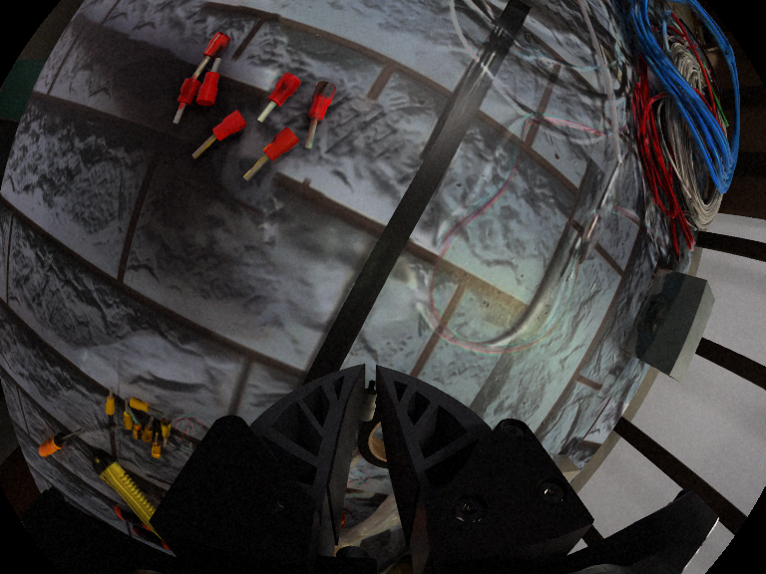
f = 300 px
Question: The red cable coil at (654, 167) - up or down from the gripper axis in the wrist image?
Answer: up

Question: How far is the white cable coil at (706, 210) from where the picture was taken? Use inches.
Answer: 7.4

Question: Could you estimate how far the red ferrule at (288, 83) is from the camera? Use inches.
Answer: 4.6

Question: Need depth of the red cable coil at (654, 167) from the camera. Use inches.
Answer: 6.6

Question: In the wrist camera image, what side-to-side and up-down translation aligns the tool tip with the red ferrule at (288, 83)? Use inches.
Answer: left: 1.6 and up: 5.5

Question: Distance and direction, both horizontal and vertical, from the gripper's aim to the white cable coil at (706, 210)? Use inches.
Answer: right: 15.2 and up: 4.4

